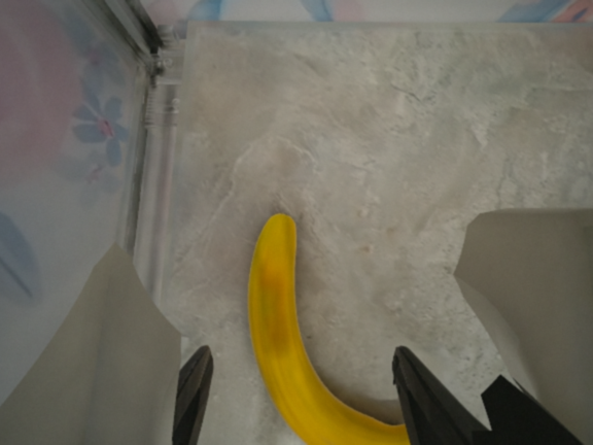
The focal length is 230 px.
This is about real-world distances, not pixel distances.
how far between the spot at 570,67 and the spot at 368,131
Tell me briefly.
~19 centimetres
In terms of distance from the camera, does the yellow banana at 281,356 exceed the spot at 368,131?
Nope.
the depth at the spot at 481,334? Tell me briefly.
It's roughly 17 centimetres from the lens.
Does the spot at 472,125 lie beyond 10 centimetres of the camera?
Yep.
